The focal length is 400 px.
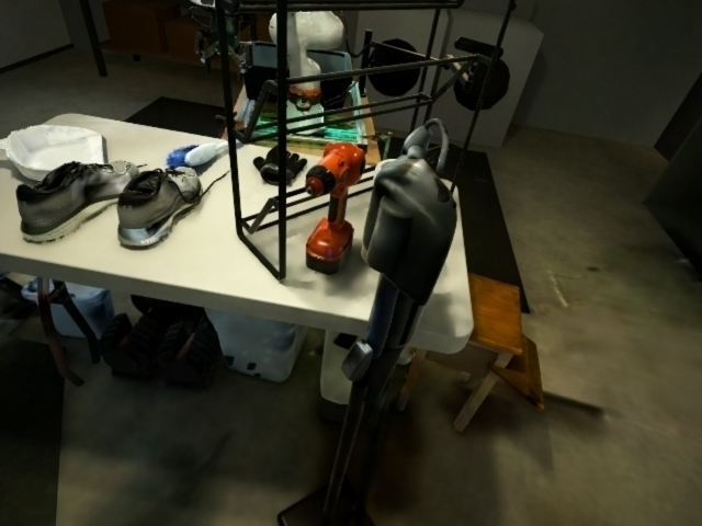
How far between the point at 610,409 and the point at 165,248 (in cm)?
181.5

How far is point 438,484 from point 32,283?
5.358ft

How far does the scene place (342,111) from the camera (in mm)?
867

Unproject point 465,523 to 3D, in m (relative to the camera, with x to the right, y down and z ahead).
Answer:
(0.368, 0.837, 1.291)

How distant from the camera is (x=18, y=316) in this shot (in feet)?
5.46

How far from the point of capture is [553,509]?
4.447 ft

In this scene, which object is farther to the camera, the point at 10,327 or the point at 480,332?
the point at 10,327

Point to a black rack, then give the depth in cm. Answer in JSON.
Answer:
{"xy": [369, 6], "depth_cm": 70.9}

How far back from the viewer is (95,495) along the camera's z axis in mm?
1227

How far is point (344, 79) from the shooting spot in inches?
65.62

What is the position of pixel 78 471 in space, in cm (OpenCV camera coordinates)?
(-86.2, 66.1, 127.0)

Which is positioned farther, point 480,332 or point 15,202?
point 480,332

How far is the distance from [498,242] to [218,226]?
1.99 meters

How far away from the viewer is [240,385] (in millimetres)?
1562

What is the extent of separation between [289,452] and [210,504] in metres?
0.28

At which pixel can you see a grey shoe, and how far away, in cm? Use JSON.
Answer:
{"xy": [145, 209], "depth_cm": 79.5}

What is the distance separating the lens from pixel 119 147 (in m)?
1.11

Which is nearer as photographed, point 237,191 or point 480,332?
point 237,191

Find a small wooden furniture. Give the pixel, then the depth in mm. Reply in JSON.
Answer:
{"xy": [517, 363], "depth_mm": 1255}

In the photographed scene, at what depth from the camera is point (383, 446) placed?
56.97 inches
